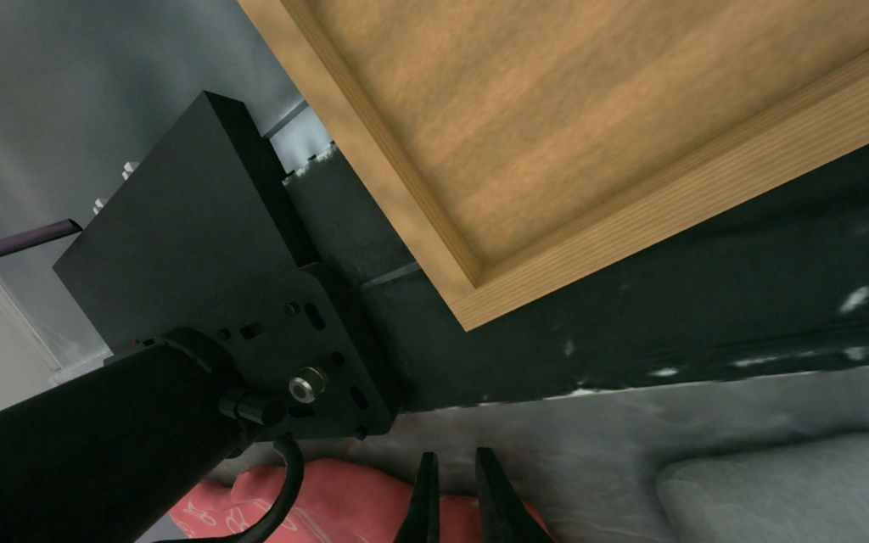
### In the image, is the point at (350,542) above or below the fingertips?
Below

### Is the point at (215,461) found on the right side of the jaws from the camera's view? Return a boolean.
False

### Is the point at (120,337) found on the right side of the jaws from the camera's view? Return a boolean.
False

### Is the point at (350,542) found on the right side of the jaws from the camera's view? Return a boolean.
False

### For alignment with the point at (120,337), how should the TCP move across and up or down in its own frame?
Left: 0.197 m, up: 0.043 m

